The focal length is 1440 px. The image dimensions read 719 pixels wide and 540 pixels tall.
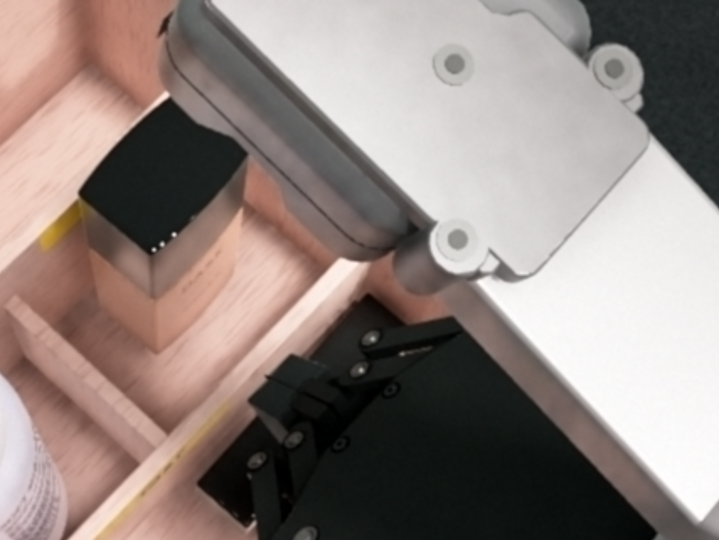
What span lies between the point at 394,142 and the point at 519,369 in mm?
35

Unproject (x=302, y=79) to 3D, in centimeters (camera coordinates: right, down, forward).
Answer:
(-0.7, -2.2, 16.8)

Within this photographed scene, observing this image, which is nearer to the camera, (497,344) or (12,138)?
(497,344)

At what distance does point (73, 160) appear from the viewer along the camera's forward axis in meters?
0.445

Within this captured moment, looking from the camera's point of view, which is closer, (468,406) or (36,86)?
(468,406)

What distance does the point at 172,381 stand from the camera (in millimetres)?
429

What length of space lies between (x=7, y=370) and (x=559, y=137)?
28.2 centimetres

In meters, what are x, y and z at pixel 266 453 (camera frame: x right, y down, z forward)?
(-0.021, 0.042, 0.327)

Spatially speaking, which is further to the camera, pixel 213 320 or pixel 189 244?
pixel 213 320

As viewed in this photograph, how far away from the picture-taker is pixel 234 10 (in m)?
0.167

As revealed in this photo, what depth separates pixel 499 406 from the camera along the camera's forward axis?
0.955 ft

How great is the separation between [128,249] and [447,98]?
0.184 m

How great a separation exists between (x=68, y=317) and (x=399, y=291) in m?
0.101

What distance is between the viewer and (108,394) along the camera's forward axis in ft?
1.209

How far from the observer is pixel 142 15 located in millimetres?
390

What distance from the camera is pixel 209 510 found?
0.419 m

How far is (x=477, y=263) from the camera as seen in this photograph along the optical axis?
0.557 ft

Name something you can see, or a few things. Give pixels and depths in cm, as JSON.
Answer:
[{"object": "foundation bottle", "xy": [206, 278], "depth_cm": 40.0}]
